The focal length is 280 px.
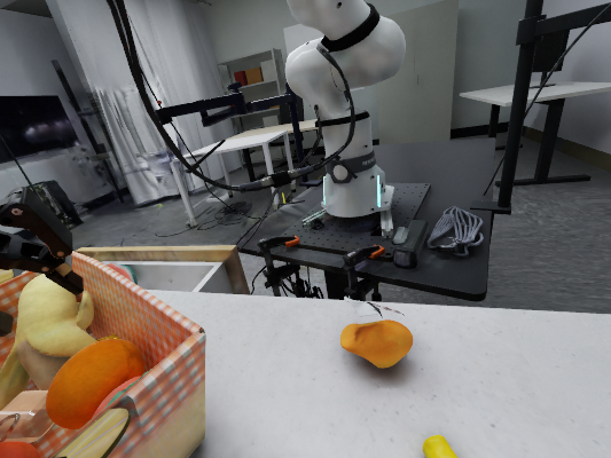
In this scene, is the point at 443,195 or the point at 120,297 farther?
the point at 443,195

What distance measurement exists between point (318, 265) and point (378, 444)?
0.45m

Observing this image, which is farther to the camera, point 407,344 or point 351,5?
point 351,5

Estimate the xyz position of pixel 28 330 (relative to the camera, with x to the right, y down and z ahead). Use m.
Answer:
(-0.243, 0.089, 0.228)

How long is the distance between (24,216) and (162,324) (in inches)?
5.24

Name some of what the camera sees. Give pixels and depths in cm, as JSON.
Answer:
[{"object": "dark elongated block", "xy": [412, 241], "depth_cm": 58.9}, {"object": "tied grey cable", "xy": [444, 221], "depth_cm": 69.2}, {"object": "orange toy", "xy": [380, 347], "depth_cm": 21.4}]

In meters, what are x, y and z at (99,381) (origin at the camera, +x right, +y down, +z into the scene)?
(-0.141, 0.104, 0.180)

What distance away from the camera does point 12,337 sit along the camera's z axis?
26.5 centimetres

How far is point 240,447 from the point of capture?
0.19m

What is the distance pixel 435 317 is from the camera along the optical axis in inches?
10.86

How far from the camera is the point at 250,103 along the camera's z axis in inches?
30.44

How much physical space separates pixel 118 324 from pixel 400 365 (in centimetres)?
25.6

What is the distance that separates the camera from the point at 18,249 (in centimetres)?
21.3

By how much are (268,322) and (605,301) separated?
1.77m

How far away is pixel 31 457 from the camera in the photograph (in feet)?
0.56

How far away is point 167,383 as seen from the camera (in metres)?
0.15

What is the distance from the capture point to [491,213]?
0.71 m

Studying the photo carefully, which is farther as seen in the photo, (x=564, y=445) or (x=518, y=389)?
(x=518, y=389)
